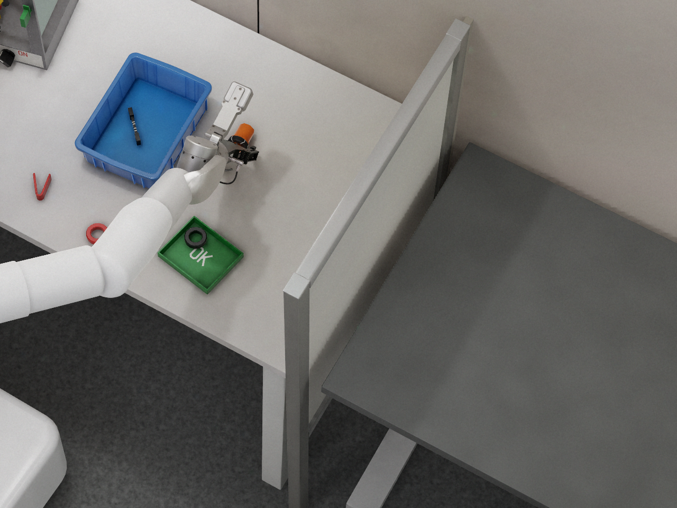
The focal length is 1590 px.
Estimate how far the tray at (220, 257) lies from the spot at (12, 400) in the physical scene.
Answer:
0.68 m
The tray at (220, 257): more than 3.8 m from the lens or not? (Y/N)
Answer:
N
How far does the spot at (12, 71) lie from the point of view of this shot?
Answer:
3.15 m
Please report the distance between the lens and the spot at (581, 344).
Answer:
2.94 m
Okay, the spot at (12, 400) versus the spot at (395, 382): which one's closer to the camera?
Answer:
the spot at (395, 382)
camera distance: the spot at (465, 503) less than the spot at (396, 387)? (Y/N)
Answer:
N
Depth estimate for the spot at (138, 410), please.
Answer:
3.62 m
